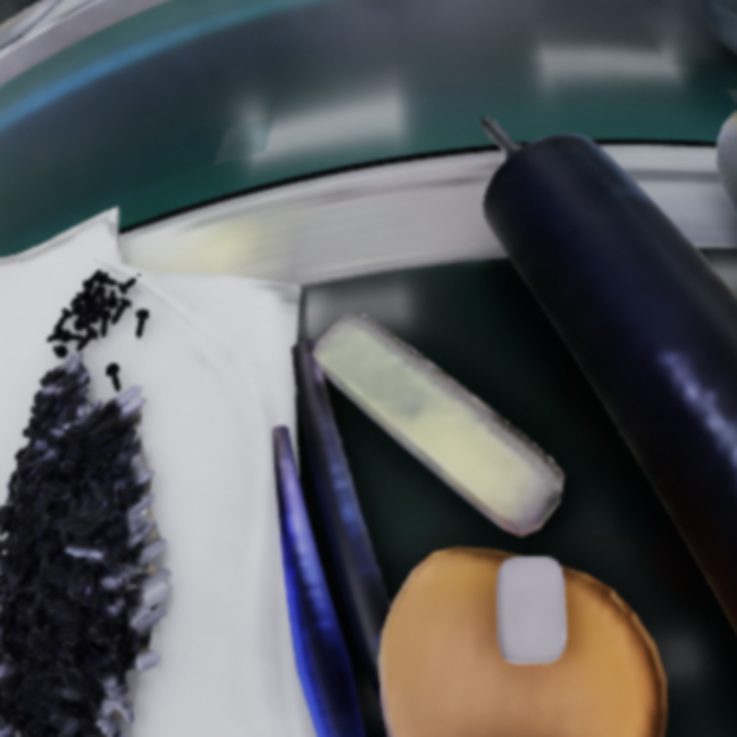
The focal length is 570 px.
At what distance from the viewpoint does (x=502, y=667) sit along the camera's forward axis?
3.65 inches

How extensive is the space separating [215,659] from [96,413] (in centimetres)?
7.8

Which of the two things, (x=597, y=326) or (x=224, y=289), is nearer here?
(x=597, y=326)

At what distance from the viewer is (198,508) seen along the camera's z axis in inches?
5.27

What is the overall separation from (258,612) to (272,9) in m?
0.447

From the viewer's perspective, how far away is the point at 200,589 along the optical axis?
12.3 centimetres

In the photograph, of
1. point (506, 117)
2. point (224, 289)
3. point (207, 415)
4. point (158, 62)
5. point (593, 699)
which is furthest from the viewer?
point (158, 62)

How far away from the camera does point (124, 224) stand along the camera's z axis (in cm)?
27.4

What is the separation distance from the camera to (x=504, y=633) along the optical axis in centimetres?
8.9

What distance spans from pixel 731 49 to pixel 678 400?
0.308m

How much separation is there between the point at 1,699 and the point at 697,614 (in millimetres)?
178

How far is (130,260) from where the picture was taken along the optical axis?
20.0 centimetres

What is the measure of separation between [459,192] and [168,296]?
0.312 ft

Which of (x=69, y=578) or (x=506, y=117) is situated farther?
(x=506, y=117)

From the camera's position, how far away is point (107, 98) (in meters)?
0.384

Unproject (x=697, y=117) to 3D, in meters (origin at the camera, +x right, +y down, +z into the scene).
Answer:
(0.148, -0.133, 0.231)

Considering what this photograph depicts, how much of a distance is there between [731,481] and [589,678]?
0.152 ft

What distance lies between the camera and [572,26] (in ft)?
0.976

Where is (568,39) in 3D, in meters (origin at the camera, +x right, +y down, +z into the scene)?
(0.100, -0.201, 0.288)

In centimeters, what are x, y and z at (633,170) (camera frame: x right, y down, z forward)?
(8.2, -7.0, 16.8)

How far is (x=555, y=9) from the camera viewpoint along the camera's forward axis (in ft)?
1.033

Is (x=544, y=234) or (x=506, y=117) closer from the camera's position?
(x=544, y=234)

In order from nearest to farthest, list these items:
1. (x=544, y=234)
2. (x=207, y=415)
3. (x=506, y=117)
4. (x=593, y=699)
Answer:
1. (x=593, y=699)
2. (x=544, y=234)
3. (x=207, y=415)
4. (x=506, y=117)
